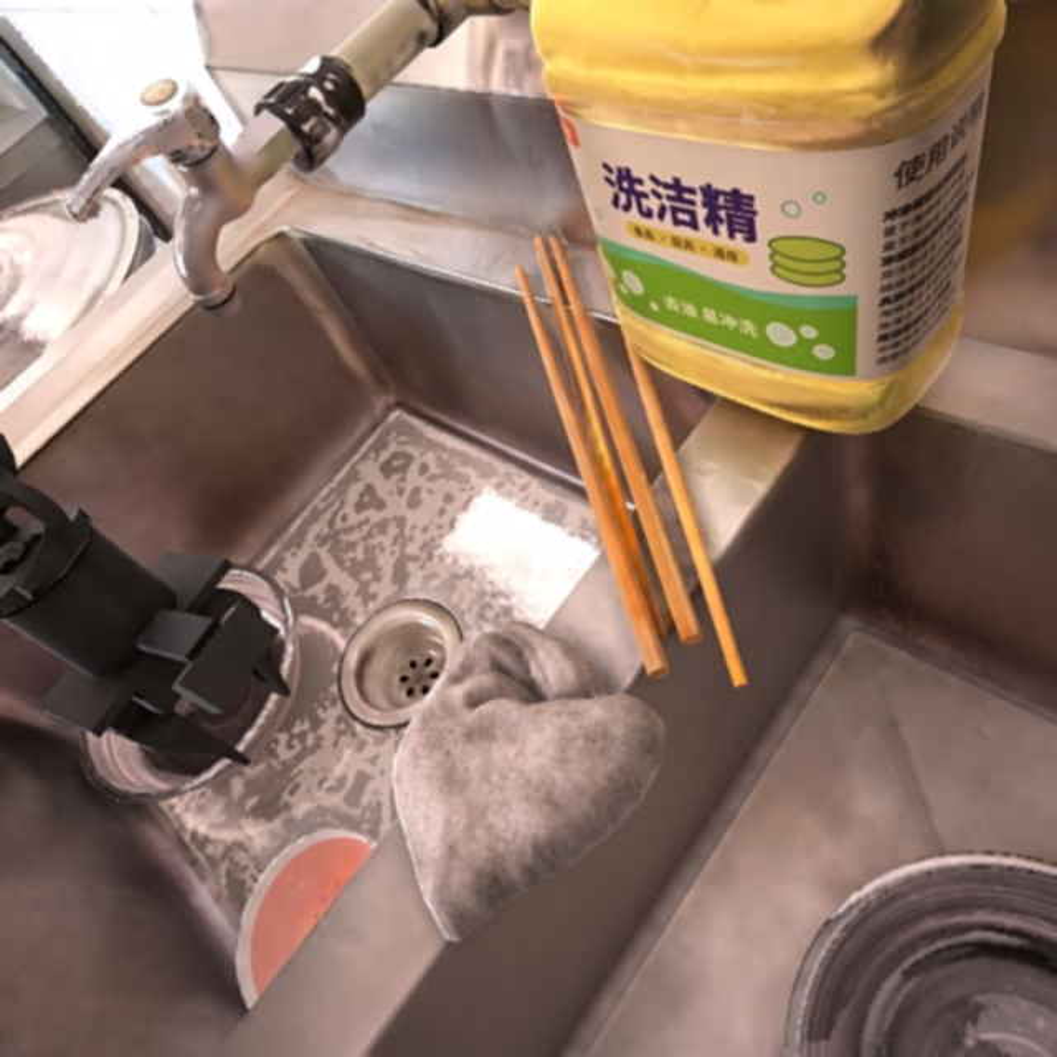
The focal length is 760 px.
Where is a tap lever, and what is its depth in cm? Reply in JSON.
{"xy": [170, 103], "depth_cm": 28.5}
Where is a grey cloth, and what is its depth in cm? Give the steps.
Location: (524, 765)
Endpoints: (440, 927), (582, 652)
Span in pixels = √((582 − 440)² + (927 − 652)²) = 309 px
True span ≈ 11.4 cm
Distance from the camera = focal length × true span ÷ span in pixels = 760 × 11.4 ÷ 309 = 28.0 cm
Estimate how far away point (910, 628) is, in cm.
49.0
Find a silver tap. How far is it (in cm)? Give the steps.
Location: (245, 164)
Endpoints: (187, 290), (247, 125)
Span in pixels = √((247 − 187)² + (290 − 125)²) = 176 px
True span ≈ 7.5 cm
Distance from the camera = focal length × true span ÷ span in pixels = 760 × 7.5 ÷ 176 = 32.4 cm
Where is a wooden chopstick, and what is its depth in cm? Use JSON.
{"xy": [587, 334], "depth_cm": 42.1}
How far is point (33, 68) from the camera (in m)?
1.034
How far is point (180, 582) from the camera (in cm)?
40.3
